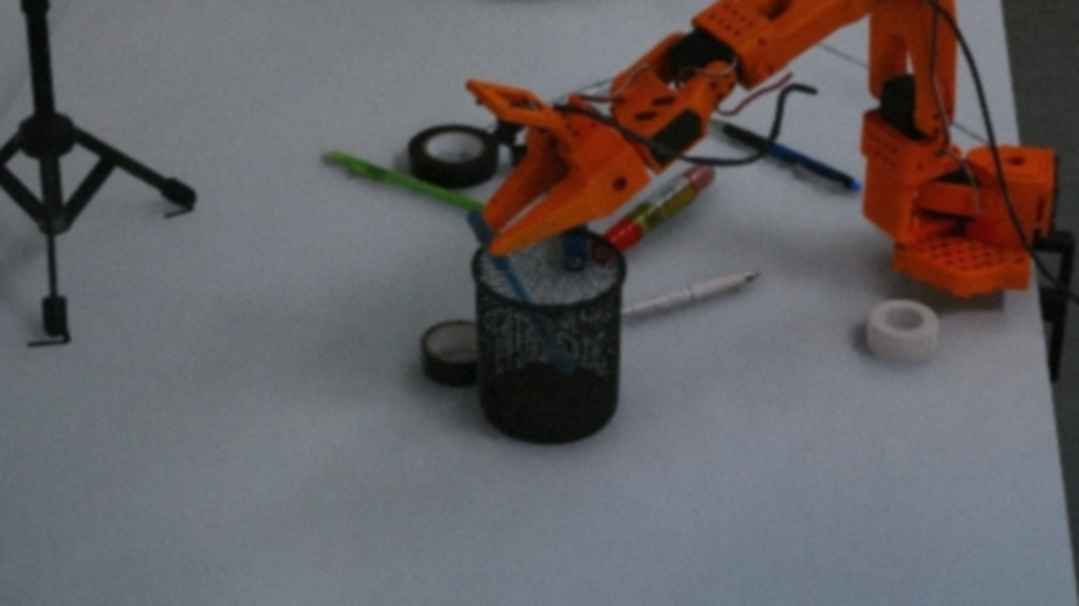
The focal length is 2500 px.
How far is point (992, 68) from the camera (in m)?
1.906
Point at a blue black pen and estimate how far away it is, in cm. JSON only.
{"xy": [811, 166], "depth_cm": 175.9}
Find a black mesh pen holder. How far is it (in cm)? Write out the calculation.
Location: (558, 414)
Edges: (476, 335), (619, 335)
Size in pixels = 619 − 476 = 143 px
Real size ≈ 8.5 cm
Depth = focal length × real size / size in pixels = 2500 × 8.5 / 143 = 148.6 cm
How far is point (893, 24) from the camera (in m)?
1.545
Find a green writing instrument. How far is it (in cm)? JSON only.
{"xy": [394, 177], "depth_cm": 174.6}
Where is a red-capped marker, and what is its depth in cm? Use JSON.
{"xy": [677, 187], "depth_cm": 170.9}
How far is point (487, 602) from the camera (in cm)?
136.6
